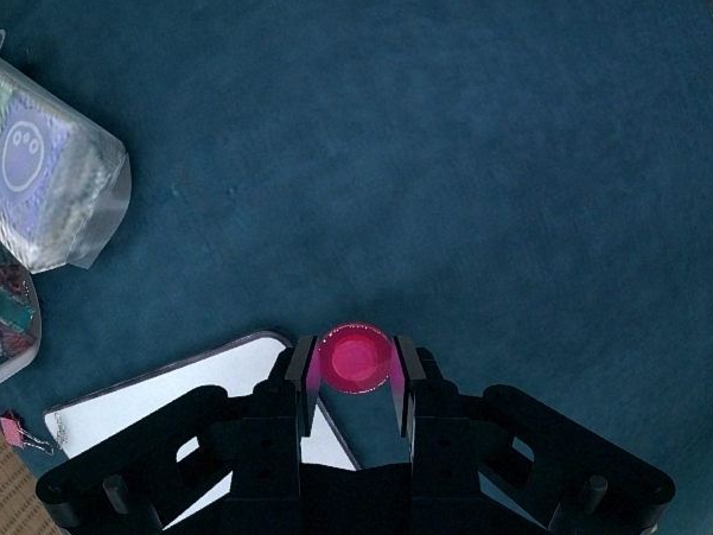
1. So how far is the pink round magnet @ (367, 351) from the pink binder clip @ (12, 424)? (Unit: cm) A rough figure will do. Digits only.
31
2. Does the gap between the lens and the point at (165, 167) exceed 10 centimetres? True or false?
true
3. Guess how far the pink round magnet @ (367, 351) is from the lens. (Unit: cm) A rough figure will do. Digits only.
14
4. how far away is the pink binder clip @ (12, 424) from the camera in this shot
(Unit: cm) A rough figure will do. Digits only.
19
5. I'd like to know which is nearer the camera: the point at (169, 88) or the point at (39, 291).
point at (169, 88)
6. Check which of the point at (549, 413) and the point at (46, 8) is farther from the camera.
point at (46, 8)
